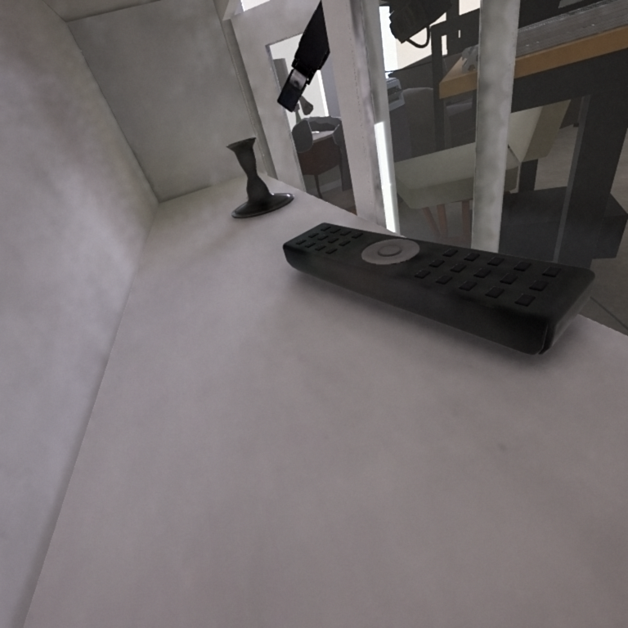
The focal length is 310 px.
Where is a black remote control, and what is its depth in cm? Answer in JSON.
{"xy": [502, 304], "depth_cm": 13.3}
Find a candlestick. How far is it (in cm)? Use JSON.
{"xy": [260, 193], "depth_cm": 45.0}
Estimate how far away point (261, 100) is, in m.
0.665
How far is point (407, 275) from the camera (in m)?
0.168
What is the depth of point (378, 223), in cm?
32.7
